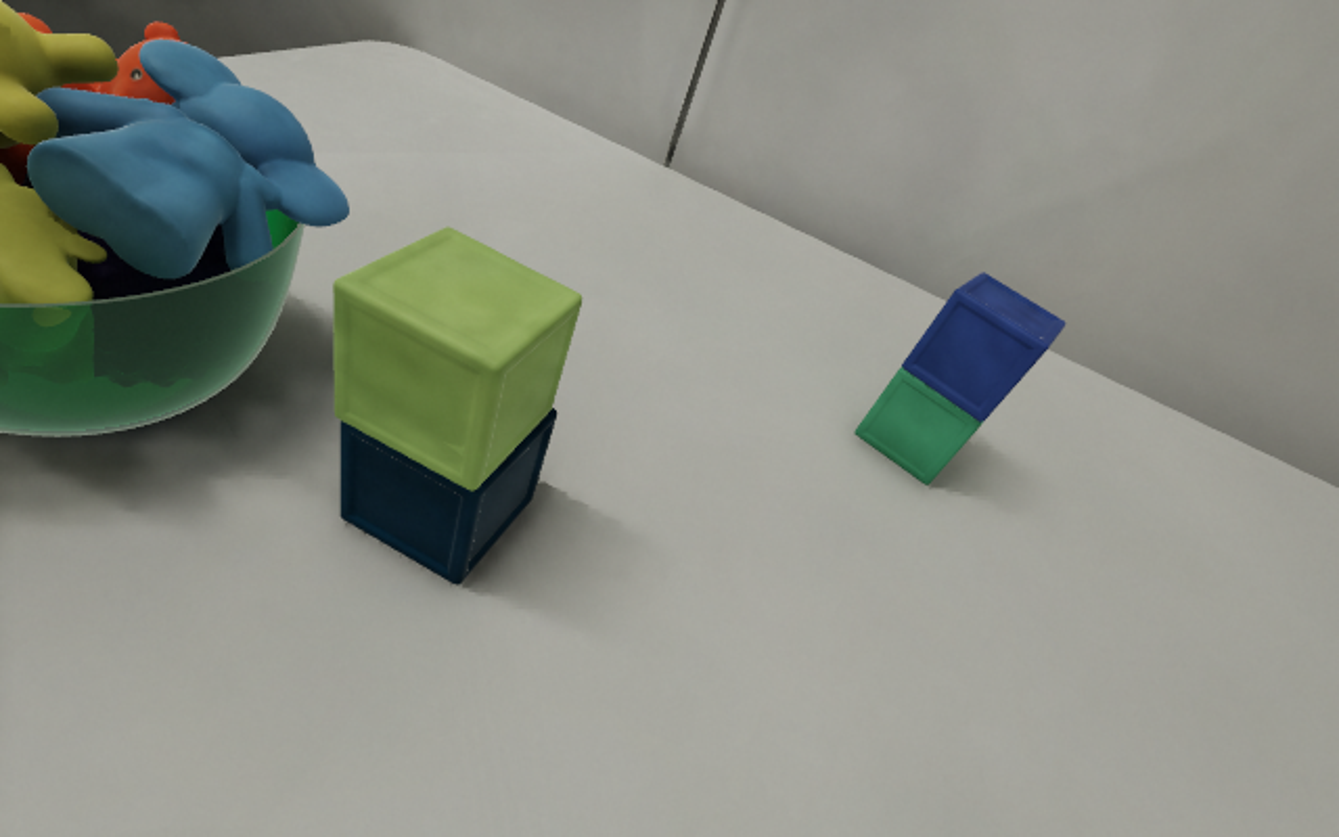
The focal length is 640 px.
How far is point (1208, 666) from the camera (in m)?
0.355
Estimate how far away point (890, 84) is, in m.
0.552
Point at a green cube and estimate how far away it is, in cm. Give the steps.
Location: (925, 421)
Opposite edges: (877, 399), (955, 455)
Span in the image = sqrt((955 - 877)^2 + (455 - 399)^2) = 96 px
Actual span ≈ 5.4 cm
Depth = focal length * actual span / span in the image = 640 * 5.4 / 96 = 36.0 cm
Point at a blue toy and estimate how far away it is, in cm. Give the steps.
Location: (222, 157)
Opposite edges: (59, 217), (289, 111)
Span in the image = sqrt((289 - 59)^2 + (217 - 111)^2) = 253 px
Actual span ≈ 8.0 cm
Depth = focal length * actual span / span in the image = 640 * 8.0 / 253 = 20.2 cm
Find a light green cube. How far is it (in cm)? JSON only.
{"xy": [411, 373], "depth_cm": 18.7}
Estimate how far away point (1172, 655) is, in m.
0.351
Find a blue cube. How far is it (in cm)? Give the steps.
Location: (976, 335)
Opposite edges: (945, 397), (1020, 293)
Span in the image = sqrt((1020 - 945)^2 + (397 - 293)^2) = 128 px
Actual span ≈ 7.5 cm
Depth = focal length * actual span / span in the image = 640 * 7.5 / 128 = 37.5 cm
